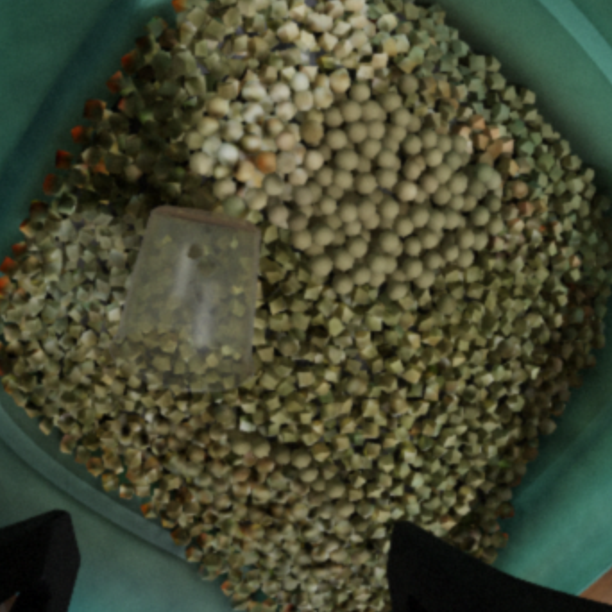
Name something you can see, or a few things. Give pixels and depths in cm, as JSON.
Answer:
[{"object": "small clear plastic cup", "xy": [210, 351], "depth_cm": 12.4}]

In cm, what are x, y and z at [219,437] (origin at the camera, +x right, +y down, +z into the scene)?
(-3.2, 5.0, 17.4)

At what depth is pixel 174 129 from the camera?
13.2 cm

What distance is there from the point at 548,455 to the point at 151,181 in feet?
0.613

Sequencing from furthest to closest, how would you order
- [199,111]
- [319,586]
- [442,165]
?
[319,586]
[442,165]
[199,111]

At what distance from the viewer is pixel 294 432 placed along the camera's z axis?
0.170 meters

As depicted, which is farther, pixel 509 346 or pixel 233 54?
pixel 509 346

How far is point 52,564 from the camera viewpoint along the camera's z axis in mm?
70

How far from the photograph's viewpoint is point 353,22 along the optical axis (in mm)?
138

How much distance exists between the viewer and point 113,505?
6.43 inches

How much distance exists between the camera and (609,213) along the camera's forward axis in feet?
0.587

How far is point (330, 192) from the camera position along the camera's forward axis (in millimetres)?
152

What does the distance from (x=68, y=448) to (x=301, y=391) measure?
0.090 metres

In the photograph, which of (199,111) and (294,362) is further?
(294,362)

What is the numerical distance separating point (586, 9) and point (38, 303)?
199mm

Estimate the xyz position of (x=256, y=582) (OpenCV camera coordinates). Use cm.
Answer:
(-1.7, 10.9, 16.6)

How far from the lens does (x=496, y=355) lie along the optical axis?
17.7cm

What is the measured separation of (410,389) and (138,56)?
0.145m
